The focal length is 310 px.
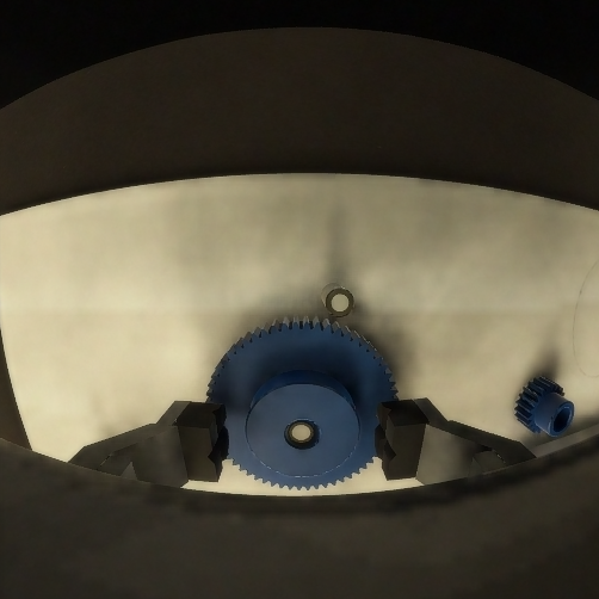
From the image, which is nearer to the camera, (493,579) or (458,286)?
(493,579)

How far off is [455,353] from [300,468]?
6.6 cm

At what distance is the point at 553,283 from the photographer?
98 mm

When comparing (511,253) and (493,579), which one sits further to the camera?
(511,253)

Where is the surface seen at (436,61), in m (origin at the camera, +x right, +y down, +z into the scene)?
(0.055, -0.097, 0.092)

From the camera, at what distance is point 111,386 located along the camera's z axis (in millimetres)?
103

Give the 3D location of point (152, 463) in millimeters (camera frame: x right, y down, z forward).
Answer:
(-35, 38, 61)

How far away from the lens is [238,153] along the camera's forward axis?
0.098m

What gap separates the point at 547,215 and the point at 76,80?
0.693 feet

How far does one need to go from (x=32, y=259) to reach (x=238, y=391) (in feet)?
0.337

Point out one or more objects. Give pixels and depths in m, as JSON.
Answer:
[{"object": "small blue gear", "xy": [547, 413], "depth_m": 0.087}, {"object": "large blue round gear", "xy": [312, 362], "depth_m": 0.091}]

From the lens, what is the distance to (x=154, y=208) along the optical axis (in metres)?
0.094

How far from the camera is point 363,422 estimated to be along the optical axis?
9.4 centimetres

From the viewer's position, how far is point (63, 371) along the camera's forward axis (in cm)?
10.2

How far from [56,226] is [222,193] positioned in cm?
7.1

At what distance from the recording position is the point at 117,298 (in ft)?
0.323

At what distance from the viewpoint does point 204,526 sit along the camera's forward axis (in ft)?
0.094
